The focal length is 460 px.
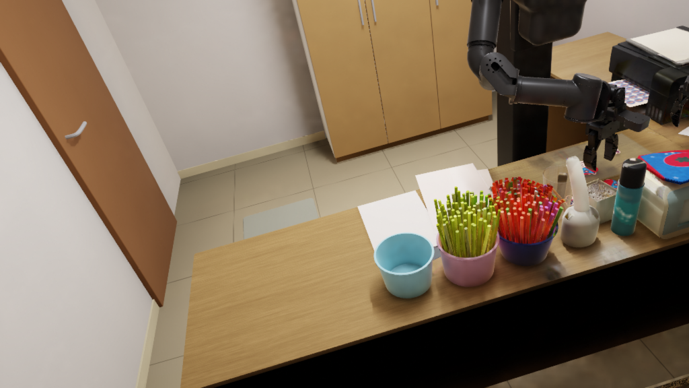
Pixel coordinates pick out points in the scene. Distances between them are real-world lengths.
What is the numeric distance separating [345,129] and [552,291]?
2.172 metres

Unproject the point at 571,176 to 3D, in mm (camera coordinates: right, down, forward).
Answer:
(590, -45, 1204)

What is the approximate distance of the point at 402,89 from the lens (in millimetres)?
3146

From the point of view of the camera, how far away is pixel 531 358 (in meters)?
1.397

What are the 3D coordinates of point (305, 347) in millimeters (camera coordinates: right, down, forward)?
(-98, 388, 1175)

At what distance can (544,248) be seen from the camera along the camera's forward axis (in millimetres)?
1189

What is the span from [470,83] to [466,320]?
2340 mm

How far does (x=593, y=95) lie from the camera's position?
4.142ft

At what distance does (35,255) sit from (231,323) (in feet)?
2.791

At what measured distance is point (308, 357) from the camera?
45.65 inches

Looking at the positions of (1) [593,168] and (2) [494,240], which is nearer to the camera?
(2) [494,240]

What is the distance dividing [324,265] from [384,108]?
6.541ft

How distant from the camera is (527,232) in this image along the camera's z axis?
1.156 metres

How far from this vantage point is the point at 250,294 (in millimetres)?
1368

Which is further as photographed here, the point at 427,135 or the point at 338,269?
the point at 427,135

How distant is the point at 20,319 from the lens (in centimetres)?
146.4

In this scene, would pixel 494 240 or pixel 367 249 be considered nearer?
pixel 494 240
